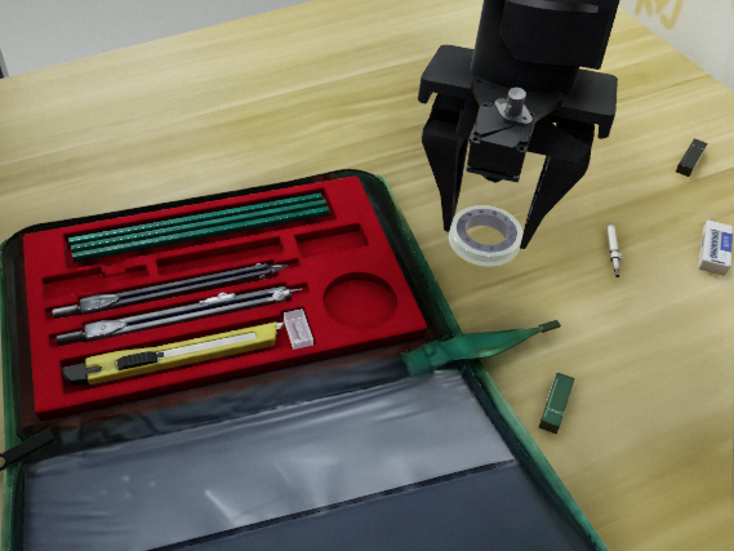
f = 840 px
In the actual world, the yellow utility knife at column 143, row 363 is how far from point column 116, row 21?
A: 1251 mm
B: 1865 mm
B: 1865 mm

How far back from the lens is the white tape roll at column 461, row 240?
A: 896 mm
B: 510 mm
B: 510 mm

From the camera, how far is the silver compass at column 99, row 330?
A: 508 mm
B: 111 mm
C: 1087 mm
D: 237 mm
A: 508 mm

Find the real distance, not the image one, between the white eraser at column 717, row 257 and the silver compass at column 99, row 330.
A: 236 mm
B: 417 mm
B: 417 mm

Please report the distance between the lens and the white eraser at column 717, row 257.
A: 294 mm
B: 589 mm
B: 589 mm

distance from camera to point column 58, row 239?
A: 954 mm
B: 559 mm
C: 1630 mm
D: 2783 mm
B: 559 mm

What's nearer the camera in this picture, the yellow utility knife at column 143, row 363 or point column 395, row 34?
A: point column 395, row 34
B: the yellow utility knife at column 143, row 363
B: the yellow utility knife at column 143, row 363

